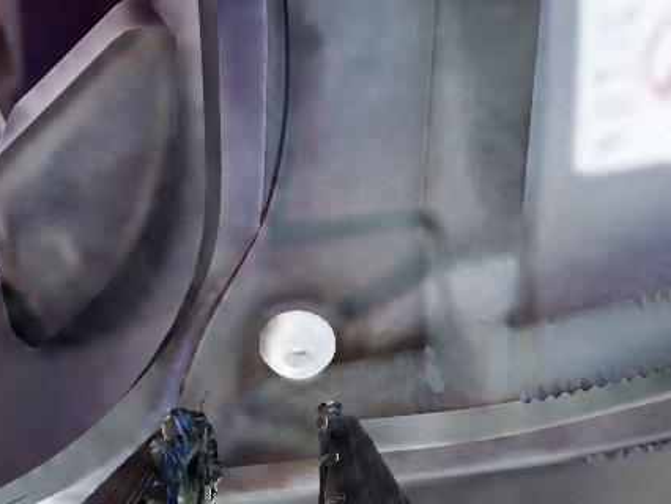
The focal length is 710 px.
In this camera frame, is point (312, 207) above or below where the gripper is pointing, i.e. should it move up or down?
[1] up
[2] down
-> 1
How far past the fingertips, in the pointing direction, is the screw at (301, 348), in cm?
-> 1.7 cm
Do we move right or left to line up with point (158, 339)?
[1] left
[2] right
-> 1
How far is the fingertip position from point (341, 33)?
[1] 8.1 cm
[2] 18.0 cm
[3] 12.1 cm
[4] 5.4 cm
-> 4
